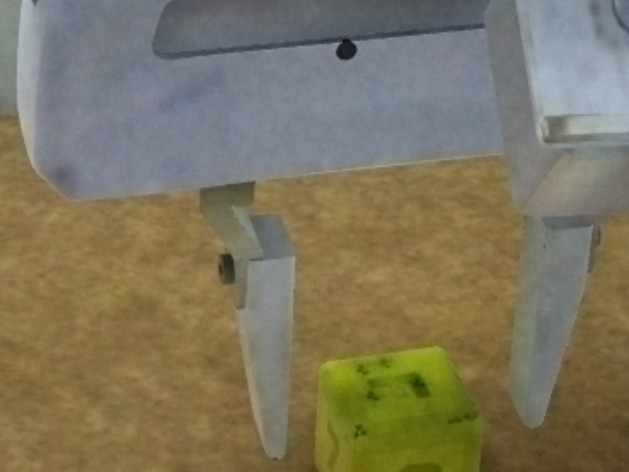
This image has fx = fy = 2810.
Query: Need to know the nearer one: the spot at pixel <297, 309> or the spot at pixel <229, 218>. Tell me briefly.
Result: The spot at pixel <229, 218>, by the look of it.
Query: Now find how far the yellow die at <418, 438> is from the spot at pixel <297, 309>. Tell me briefly.
Result: 11.4 centimeters
Query: whats closer to the camera the spot at pixel <34, 48> or the spot at pixel <583, 435>
Tell me briefly.
Result: The spot at pixel <34, 48>.
Query: Can you tell how far the yellow die at <418, 438> is from the camera? Tell me briefly.
Result: 74.4 centimeters.
Query: Checking: how far is the spot at pixel <212, 290> from my camera right now? Tell me briefly.
Result: Around 85.4 centimeters.
Query: Quick one: depth of the spot at pixel <490, 132>? Answer in a sentence.
Result: Its depth is about 69.2 centimeters.
Query: Judging from the image, how far is the spot at pixel <229, 218> from the spot at pixel <162, 79>? Answer in a sentence.
Result: It comes to 5.1 centimeters.
Query: Work out how far the spot at pixel <212, 290> is from the spot at pixel <583, 435>. Answer in a sentence.
Result: My estimate is 12.6 centimeters.
